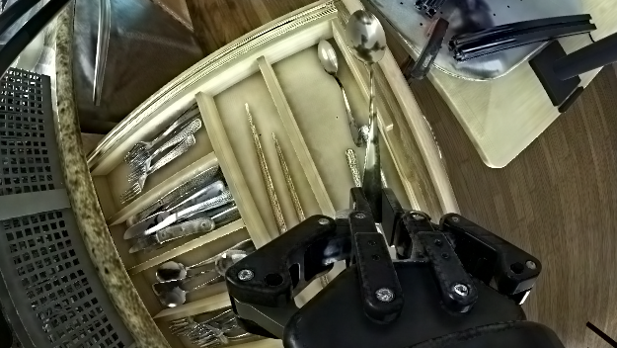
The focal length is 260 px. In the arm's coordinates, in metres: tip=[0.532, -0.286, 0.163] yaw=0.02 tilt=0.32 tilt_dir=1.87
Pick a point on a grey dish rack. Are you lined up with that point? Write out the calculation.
Grey dish rack: pixel (46, 207)
Spot straight below the gripper: (358, 183)
Error right in the picture ≈ -0.396 m
Error up in the picture ≈ -0.032 m
Picture right, in the arm's axes = (cos(yaw), sin(yaw)) = (cos(0.02), sin(0.02)) = (1.000, 0.020)
Picture up, in the arm's axes = (-sin(yaw), cos(yaw)) = (-0.020, 1.000)
Move = error right · picture right + error up · picture up = -0.396 · (1.000, 0.020) + (-0.032) · (-0.020, 1.000) = (-0.395, -0.040) m
Goal = tip + move = (0.532, -0.286) + (-0.395, -0.040) = (0.137, -0.326) m
Distance to move = √((-0.395)² + (-0.040)²) = 0.397 m
Lined up (within 0.02 m)? 0.397 ≥ 0.02, so no
